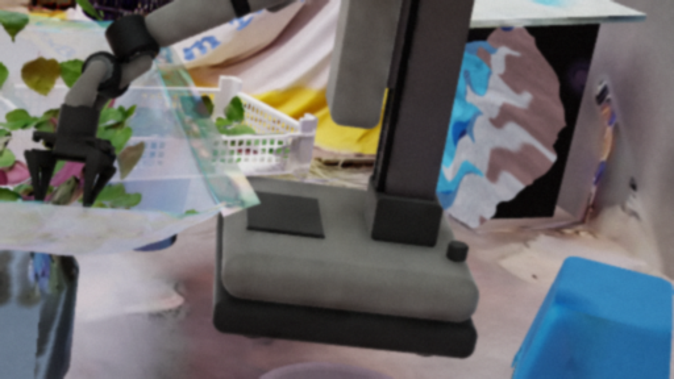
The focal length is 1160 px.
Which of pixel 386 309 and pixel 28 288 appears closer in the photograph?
pixel 28 288

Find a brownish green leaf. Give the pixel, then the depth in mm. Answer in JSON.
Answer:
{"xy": [128, 154], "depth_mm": 1855}

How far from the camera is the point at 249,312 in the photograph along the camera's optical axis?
6.803 ft

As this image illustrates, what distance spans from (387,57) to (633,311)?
62.2cm

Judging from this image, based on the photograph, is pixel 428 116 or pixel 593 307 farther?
pixel 428 116

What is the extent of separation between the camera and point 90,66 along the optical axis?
1.616m

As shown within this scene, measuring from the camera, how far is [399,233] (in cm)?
222.0

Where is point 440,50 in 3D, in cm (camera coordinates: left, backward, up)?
(-19.0, -213.0, 25.5)

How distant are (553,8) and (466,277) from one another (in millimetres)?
978

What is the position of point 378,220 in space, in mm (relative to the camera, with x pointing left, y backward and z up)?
(-79, -2208, -59)

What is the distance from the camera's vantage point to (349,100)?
6.936ft

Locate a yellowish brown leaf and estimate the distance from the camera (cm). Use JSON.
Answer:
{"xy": [42, 73], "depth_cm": 207.3}

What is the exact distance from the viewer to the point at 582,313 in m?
1.969

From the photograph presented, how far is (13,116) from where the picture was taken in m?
2.034

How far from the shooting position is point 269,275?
6.757ft

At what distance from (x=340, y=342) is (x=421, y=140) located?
410mm

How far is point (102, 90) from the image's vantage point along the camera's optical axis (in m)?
1.626

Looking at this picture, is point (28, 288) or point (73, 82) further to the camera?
point (73, 82)

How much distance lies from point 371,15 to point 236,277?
1.717ft

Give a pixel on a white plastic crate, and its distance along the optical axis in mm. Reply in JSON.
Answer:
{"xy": [298, 141], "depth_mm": 2472}

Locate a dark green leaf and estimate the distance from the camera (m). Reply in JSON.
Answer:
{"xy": [12, 28], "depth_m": 2.069}
